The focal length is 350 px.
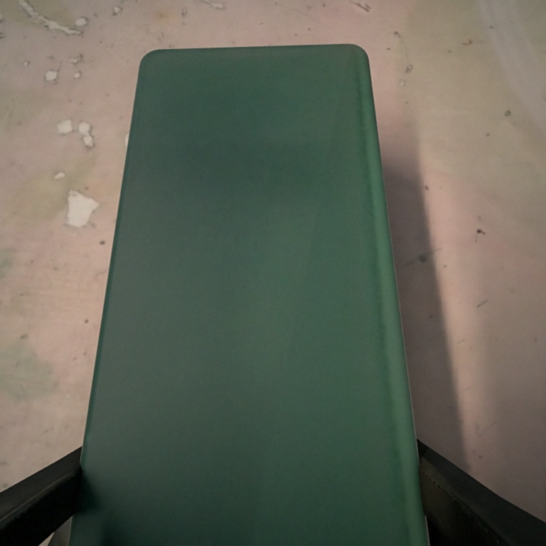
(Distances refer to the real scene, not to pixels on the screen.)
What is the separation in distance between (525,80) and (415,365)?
0.467 ft

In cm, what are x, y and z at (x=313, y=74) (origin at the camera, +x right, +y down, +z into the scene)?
(1.2, -5.9, 10.3)

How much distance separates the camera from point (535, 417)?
11.8 cm

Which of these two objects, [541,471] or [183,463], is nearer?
[183,463]

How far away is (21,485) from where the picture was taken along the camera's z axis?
0.064 m

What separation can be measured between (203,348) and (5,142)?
0.144 metres

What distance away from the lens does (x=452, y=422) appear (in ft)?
0.386

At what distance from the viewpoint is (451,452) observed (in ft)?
0.377

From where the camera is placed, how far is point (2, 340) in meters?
0.126

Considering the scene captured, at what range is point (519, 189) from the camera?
143 mm

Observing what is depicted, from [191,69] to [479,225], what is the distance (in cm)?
12.0

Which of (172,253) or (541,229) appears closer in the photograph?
(172,253)

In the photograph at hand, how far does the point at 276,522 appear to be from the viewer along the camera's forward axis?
6.8cm

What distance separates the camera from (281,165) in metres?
0.093

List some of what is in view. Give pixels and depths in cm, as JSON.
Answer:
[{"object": "dark green case", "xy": [313, 424], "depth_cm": 7.3}]

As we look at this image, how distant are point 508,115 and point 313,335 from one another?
0.148 m

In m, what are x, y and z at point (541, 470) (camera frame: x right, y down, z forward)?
(0.088, 0.064, 0.113)

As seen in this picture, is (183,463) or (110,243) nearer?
(183,463)
